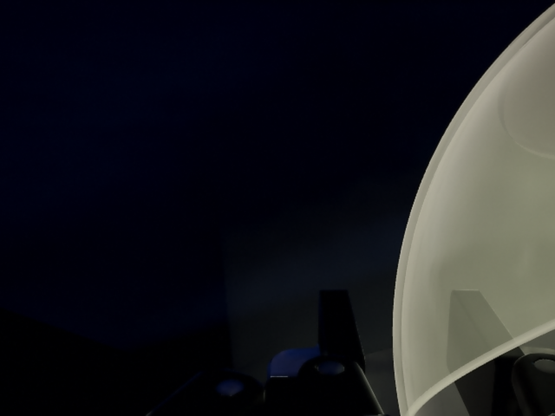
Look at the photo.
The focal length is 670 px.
1. Distance the end effector must still advance to come level with the point at <162, 347> (inches)?
Close to 6.5 inches.
2. Is the point at <192, 198> beyond where the jaws end up after a 2 inches advance along their pointing direction?
Yes.
3. Quick check: fingertips to the point at <231, 213>, along the approach axis, how far (inches)?
Something like 3.0 inches.
4. Relative to the claw's center line in the wrist camera, how far up or down is the point at <162, 347> (inches)?
Roughly 3.6 inches down.
5. hand lined up w/ the point at <192, 198> to within 1.5 inches?
No.
